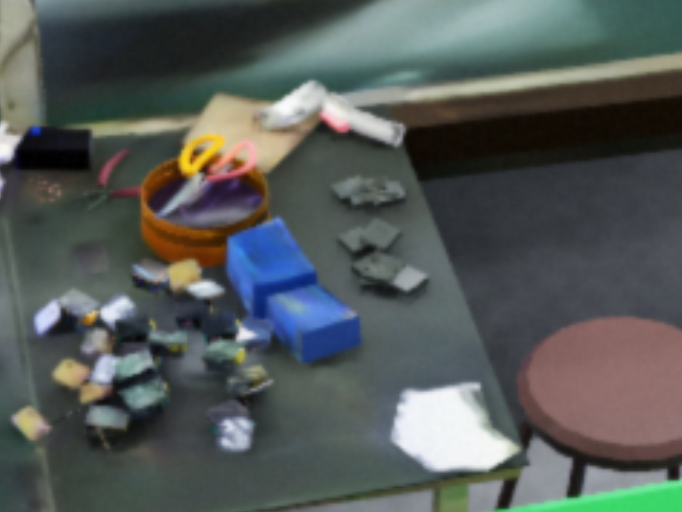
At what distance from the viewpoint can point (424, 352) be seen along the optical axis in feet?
10.43

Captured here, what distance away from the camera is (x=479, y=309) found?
4.41m

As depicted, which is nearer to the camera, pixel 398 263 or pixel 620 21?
pixel 398 263

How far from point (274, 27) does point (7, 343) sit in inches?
32.15

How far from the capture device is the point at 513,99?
364.0 centimetres

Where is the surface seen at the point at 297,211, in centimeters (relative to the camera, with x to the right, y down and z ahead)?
(-5.8, -5.9, 341.8)

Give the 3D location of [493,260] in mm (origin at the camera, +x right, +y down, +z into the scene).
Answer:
(269, 8, 4524)

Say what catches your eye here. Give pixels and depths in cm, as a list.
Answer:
- scissors (188, 197): 333.5 cm
- white paper (447, 418): 307.1 cm
- orange round container (214, 254): 330.9 cm

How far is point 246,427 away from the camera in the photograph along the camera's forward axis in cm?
303.5

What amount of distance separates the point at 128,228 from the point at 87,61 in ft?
1.40

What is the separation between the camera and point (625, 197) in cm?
467.5

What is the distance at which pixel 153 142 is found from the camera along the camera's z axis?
3.55m

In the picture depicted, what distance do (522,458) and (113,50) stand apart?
1061mm

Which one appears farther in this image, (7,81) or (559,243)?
(559,243)

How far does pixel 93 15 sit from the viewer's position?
383.0 cm

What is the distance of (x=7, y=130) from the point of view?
3.53 meters

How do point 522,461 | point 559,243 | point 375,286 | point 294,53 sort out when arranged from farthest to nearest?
1. point 559,243
2. point 294,53
3. point 375,286
4. point 522,461

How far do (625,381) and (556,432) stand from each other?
0.468ft
